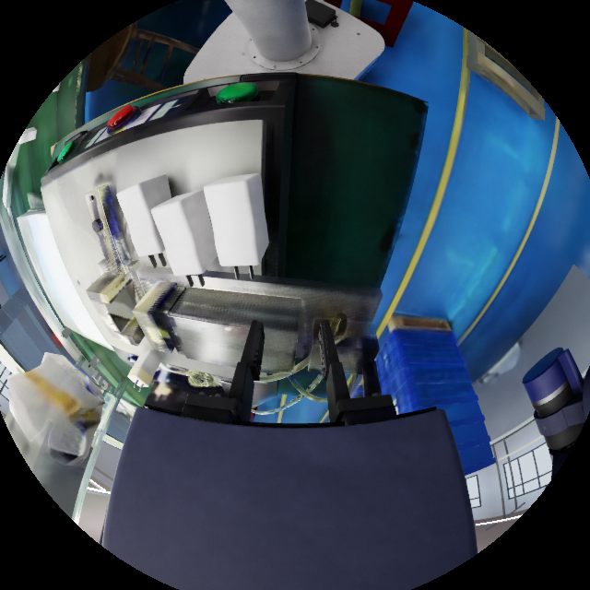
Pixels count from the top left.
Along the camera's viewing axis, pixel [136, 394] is 1.073 m out.
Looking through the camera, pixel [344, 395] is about 0.096 m away.
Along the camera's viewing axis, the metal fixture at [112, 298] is 0.182 m out.
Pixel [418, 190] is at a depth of 0.931 m.
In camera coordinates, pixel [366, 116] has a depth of 0.177 m.
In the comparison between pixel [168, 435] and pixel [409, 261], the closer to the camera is pixel [168, 435].
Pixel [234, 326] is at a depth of 0.178 m.
